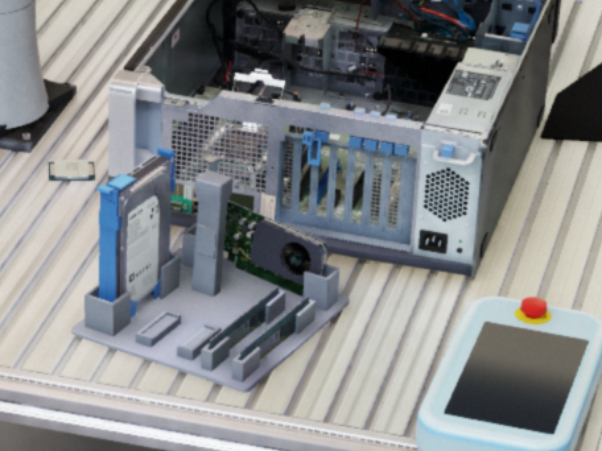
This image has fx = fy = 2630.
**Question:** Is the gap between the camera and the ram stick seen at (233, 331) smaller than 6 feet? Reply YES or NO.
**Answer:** NO

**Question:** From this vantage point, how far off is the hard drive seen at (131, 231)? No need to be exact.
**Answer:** Roughly 9 feet

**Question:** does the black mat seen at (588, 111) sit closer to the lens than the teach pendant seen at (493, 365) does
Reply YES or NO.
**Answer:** NO

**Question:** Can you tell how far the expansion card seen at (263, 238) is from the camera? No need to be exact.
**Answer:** Roughly 9 feet

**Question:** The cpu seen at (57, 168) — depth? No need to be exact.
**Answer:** Roughly 10 feet

